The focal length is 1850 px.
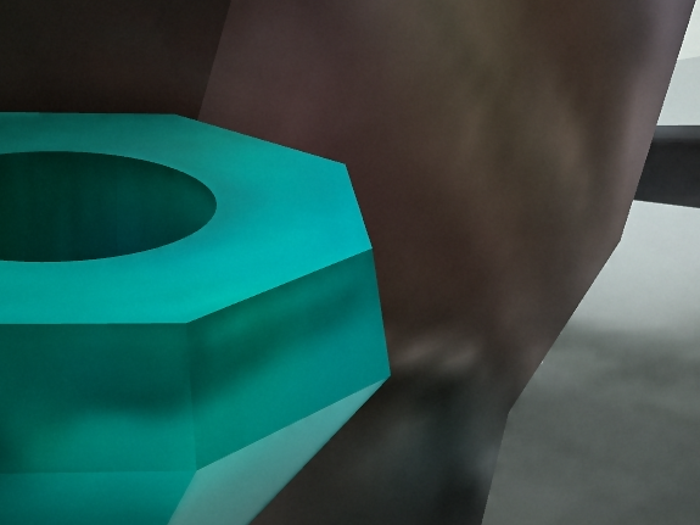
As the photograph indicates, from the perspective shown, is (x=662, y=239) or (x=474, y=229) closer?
(x=474, y=229)

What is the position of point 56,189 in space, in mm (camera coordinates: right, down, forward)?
(-62, -15, 392)

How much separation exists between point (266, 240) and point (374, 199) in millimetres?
152

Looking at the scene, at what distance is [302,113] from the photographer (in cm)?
45.7

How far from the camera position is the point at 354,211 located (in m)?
0.362

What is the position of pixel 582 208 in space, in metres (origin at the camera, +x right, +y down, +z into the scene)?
(0.072, -0.017, 0.571)

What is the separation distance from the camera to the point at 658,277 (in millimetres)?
921

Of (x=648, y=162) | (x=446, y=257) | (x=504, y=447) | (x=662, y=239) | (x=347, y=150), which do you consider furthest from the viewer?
(x=662, y=239)

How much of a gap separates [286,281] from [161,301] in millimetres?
24

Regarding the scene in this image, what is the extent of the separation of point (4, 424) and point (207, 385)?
34 mm

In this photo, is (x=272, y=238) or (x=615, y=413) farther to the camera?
(x=615, y=413)

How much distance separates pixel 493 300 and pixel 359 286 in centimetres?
22.1

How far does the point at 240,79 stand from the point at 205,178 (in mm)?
65

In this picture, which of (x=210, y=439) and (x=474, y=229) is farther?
(x=474, y=229)

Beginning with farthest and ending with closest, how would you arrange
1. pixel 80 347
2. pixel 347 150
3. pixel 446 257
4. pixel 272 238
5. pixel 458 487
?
1. pixel 458 487
2. pixel 446 257
3. pixel 347 150
4. pixel 272 238
5. pixel 80 347

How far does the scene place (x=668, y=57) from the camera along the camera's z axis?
58.5cm

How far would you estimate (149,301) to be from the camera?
1.032 feet

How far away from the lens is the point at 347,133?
47.3 centimetres

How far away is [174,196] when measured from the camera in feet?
1.258

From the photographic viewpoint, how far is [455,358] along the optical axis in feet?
1.824

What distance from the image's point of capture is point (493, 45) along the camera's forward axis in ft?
1.651

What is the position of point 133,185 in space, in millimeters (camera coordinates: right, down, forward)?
(-45, -16, 389)
